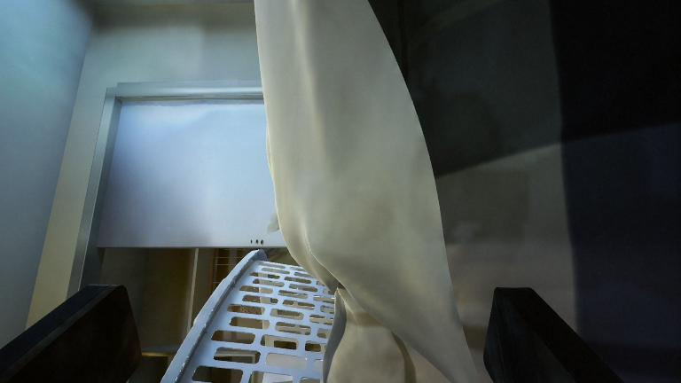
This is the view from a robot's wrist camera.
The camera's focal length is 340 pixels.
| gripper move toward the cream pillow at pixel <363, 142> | 1.4 centimetres right / 3.4 centimetres up / 3.1 centimetres forward |
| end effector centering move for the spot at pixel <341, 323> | 0.8 centimetres right / 11.7 centimetres down |
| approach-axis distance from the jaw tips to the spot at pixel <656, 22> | 6.3 centimetres |
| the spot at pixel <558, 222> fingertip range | 9.8 centimetres |
